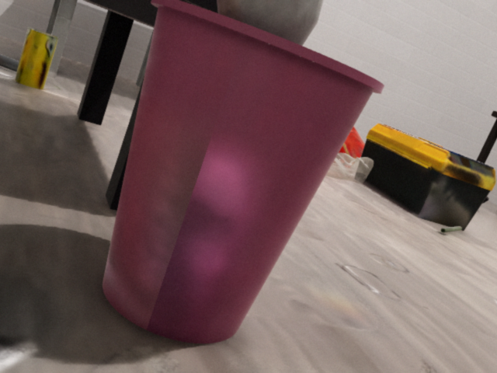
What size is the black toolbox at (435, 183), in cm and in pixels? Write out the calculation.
Real size ≈ 38.8 cm
Opposite edges: (361, 153), (482, 203)
Apparent size = √((482 − 361)² + (203 − 153)²) = 131 px
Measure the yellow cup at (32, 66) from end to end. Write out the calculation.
Real size ≈ 12.4 cm
Opposite edges: (27, 86), (43, 31)
Apparent size = √((43 − 27)² + (86 − 31)²) = 57 px
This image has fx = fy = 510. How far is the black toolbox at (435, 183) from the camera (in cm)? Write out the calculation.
Depth = focal length × real size ÷ apparent size = 510 × 38.8 ÷ 131 = 151.1 cm
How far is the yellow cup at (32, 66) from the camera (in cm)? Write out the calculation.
Depth = focal length × real size ÷ apparent size = 510 × 12.4 ÷ 57 = 110.9 cm
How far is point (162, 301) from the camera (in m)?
0.38
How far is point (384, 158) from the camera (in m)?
1.55
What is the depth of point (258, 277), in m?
0.40
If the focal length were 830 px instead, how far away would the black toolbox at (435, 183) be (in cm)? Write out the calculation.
Depth = focal length × real size ÷ apparent size = 830 × 38.8 ÷ 131 = 245.8 cm
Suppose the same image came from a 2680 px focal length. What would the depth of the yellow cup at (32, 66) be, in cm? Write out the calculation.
Depth = focal length × real size ÷ apparent size = 2680 × 12.4 ÷ 57 = 583.0 cm
